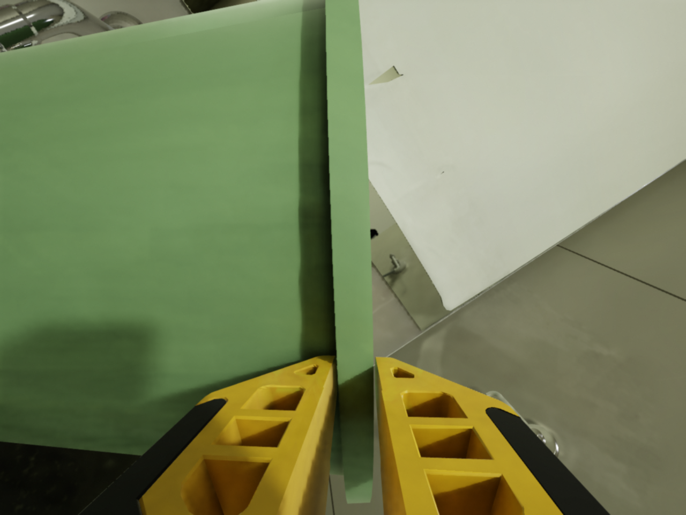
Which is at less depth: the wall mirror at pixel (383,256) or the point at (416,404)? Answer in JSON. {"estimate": "point at (416,404)"}
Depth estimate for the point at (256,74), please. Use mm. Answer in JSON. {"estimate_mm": 98}
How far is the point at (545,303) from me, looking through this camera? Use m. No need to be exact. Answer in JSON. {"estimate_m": 0.53}
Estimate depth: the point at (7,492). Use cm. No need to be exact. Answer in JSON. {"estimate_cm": 31}
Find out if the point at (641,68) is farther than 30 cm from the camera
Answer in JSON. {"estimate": true}
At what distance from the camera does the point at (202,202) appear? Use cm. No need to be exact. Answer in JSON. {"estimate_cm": 9}
